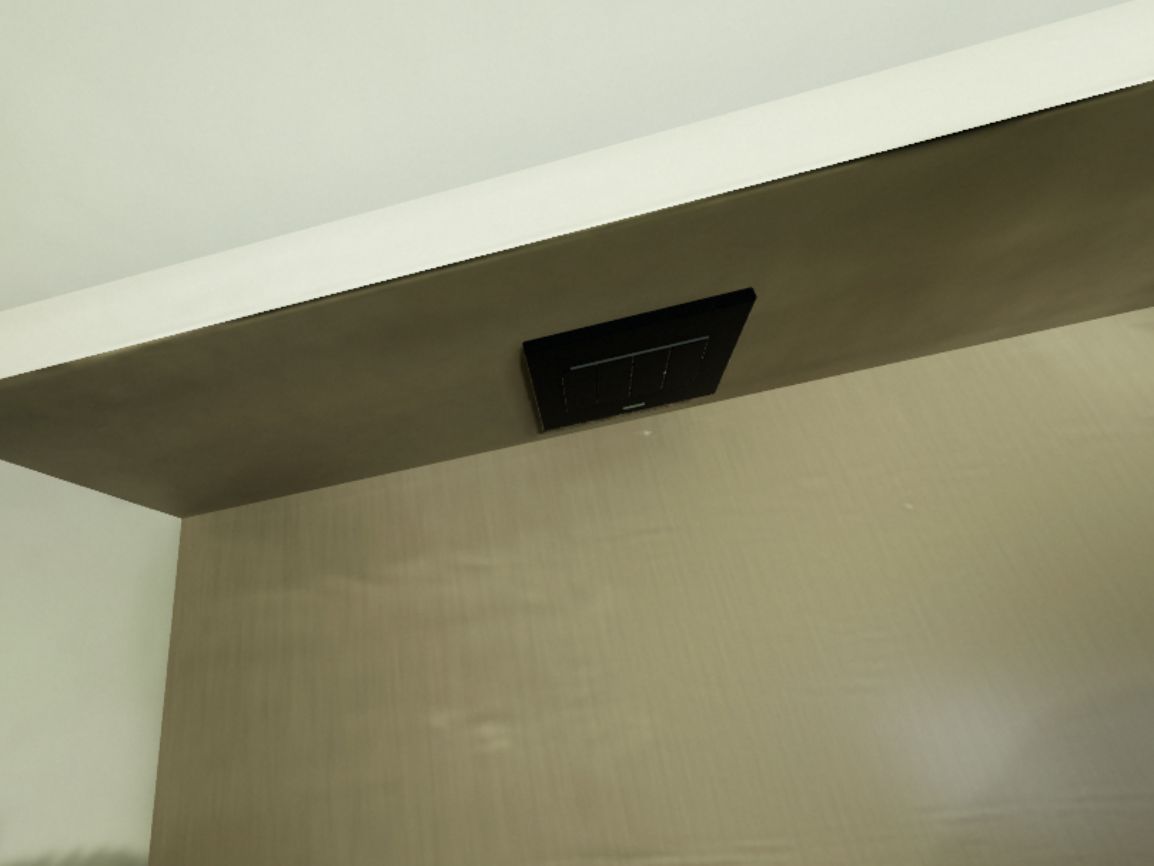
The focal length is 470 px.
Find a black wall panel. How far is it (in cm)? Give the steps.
Pixel: (544, 370)
Opposite edges: (533, 388), (738, 339)
Apparent size = √((738 - 533)² + (388 - 339)²) = 211 px
Physical size ≈ 12.0 cm
Depth = focal length × physical size / apparent size = 470 × 12.0 / 211 = 26.7 cm
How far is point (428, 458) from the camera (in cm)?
36.4
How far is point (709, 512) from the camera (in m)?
0.326
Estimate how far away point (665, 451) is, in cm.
34.6
